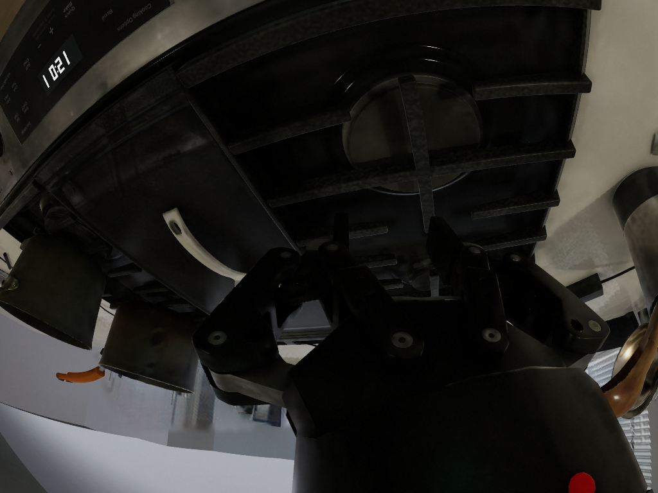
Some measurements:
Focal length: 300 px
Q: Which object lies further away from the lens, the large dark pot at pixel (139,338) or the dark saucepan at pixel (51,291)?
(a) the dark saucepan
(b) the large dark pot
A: b
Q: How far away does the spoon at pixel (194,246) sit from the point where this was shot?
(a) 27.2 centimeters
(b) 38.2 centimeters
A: a
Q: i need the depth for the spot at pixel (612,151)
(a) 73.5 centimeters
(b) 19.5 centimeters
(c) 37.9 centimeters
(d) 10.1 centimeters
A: b
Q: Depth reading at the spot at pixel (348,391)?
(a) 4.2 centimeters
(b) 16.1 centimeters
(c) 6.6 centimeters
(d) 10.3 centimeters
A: c
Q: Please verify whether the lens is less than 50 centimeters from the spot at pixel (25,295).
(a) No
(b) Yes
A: b
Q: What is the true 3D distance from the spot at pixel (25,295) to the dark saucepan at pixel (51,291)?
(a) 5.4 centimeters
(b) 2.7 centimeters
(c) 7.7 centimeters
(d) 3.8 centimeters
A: d
